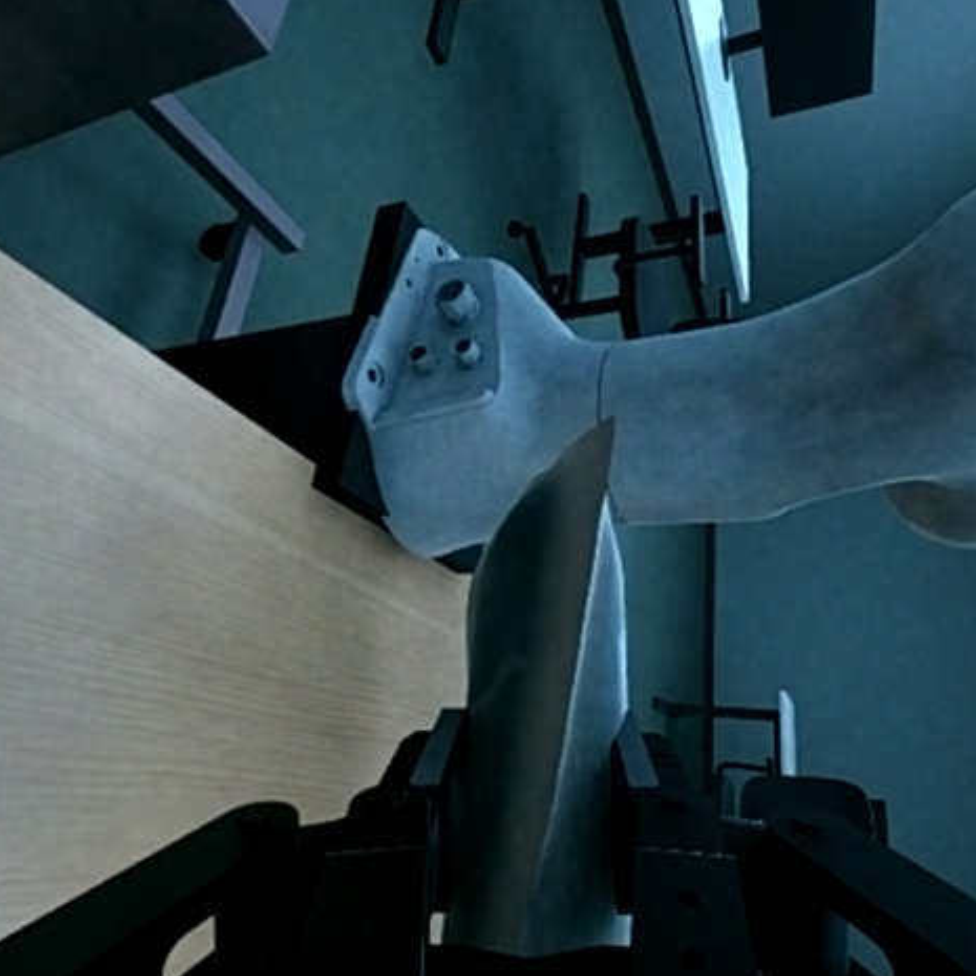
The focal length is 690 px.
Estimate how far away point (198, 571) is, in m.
0.31
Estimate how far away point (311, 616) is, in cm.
37.8
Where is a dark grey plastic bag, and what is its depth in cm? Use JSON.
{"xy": [559, 597], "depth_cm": 13.1}
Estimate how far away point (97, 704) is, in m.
0.27
